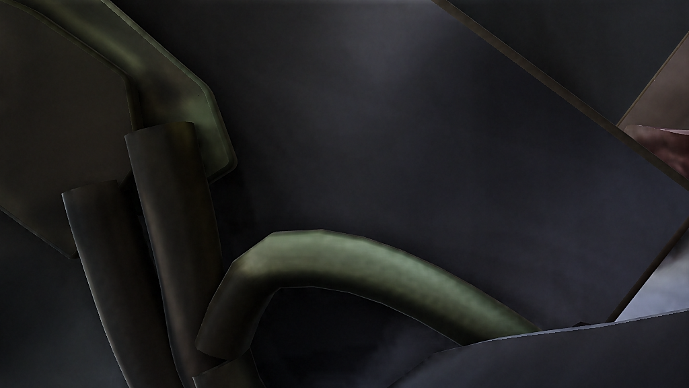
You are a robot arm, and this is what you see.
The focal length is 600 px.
I need to know if the spot at (53, 322) is closer than 23 centimetres to the camera. Return JSON. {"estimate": true}
how far away is the spot at (570, 271) from the camera in this shot
Report lengths in cm. Round it. Return JSON. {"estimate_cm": 10}
how far apart the spot at (53, 322) and the spot at (234, 213)
Report lengths in cm. Round it. Return JSON. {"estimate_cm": 4}
Not the pixel distance, the real one: how far is the spot at (570, 271) from the spot at (274, 207) in cm? Round it. Return JSON. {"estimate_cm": 5}
The spot at (274, 207) — depth in cm? Round it. Return JSON. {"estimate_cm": 10}
Please give distance of the spot at (328, 256) from the spot at (16, 356). Report lengths in cm. Round it. Return JSON. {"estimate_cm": 6}
The spot at (16, 356) — depth in cm? Round it. Return JSON. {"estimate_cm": 10}
